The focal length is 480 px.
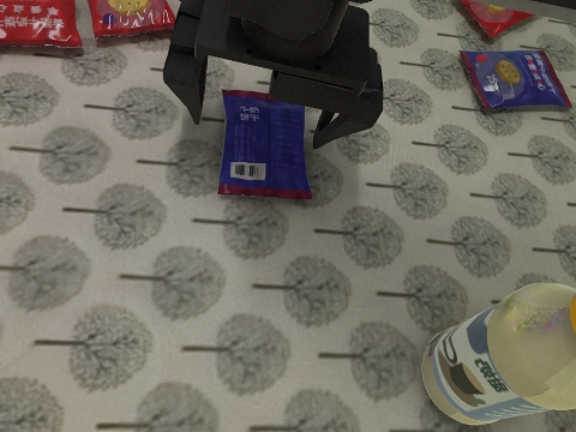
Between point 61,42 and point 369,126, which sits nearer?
point 369,126

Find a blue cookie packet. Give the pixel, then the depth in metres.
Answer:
(511, 70), 0.454 metres

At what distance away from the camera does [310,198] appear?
0.358 meters

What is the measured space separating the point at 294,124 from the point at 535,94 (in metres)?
0.236

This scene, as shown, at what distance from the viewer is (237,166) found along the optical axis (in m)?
0.349

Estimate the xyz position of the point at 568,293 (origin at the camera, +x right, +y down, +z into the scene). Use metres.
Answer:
(0.135, 0.037, 0.239)

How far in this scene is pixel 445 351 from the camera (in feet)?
0.978

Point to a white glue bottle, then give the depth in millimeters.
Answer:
(504,367), 244 millimeters

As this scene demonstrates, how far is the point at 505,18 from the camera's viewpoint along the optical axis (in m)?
0.489

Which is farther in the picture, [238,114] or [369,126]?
[238,114]

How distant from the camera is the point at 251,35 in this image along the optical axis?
269 millimetres

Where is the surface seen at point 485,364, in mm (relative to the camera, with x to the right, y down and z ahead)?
(104, 78, 259)

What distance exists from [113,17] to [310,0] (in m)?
0.227

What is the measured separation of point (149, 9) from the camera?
1.293 feet

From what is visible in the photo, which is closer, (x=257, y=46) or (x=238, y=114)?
(x=257, y=46)

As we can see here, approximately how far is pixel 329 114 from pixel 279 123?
0.040 meters

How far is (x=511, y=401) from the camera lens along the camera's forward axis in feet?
0.841

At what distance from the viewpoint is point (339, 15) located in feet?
0.842

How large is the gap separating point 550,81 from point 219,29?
35.0 centimetres
